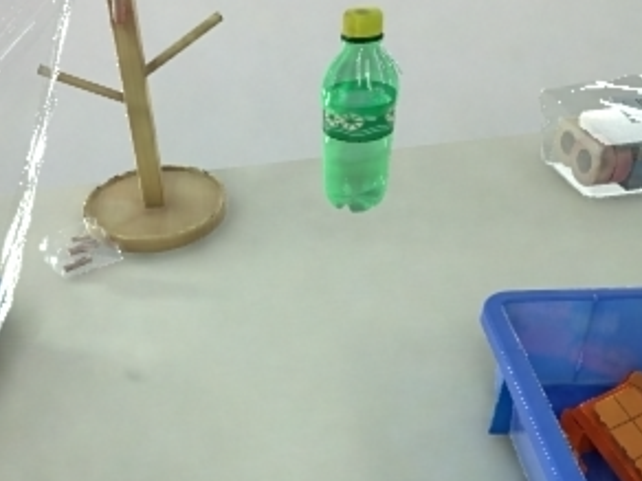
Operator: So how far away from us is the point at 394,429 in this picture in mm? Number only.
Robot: 382
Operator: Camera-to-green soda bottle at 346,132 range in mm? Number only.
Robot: 525
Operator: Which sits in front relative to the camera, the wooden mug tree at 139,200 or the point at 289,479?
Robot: point at 289,479
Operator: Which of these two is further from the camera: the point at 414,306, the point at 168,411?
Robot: point at 414,306
